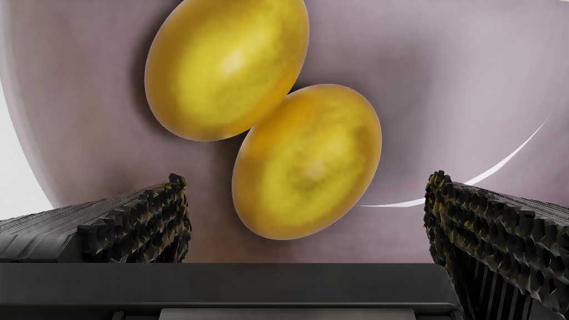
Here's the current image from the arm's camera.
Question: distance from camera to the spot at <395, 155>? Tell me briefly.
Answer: That's 234mm.

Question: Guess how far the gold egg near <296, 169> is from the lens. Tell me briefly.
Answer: Estimated at 189mm.

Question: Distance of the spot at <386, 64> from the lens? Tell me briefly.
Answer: It's roughly 219mm from the lens.

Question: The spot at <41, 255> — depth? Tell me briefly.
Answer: The depth is 79mm.

